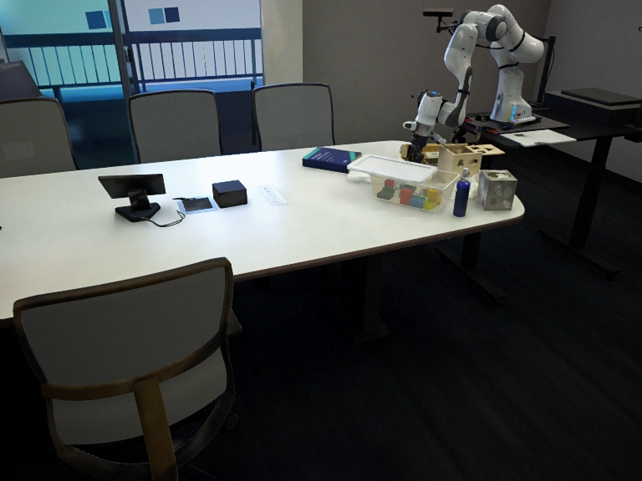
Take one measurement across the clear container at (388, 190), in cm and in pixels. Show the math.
Actual size ≈ 33.5 cm
Opposite edges: (370, 178), (452, 194)
Size in the image = sqrt((452 - 370)^2 + (194 - 178)^2) = 84 px
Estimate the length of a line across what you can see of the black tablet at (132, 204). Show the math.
Actual size ≈ 18.5 cm
Opposite edges: (131, 174), (133, 222)
Size in the image = sqrt((133 - 131)^2 + (222 - 174)^2) = 48 px
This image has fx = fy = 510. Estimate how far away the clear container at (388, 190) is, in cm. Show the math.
Distance from the camera = focal length * actual size / size in the image = 510 * 33.5 / 84 = 203.4 cm
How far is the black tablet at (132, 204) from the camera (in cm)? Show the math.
Distance from the camera = focal length * actual size / size in the image = 510 * 18.5 / 48 = 196.6 cm
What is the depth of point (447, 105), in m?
2.234
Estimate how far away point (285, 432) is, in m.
1.999
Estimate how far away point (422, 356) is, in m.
2.393
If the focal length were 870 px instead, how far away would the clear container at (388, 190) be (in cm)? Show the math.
Distance from the camera = focal length * actual size / size in the image = 870 * 33.5 / 84 = 347.0 cm
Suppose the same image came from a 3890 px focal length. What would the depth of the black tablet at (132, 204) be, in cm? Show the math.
Distance from the camera = focal length * actual size / size in the image = 3890 * 18.5 / 48 = 1499.3 cm
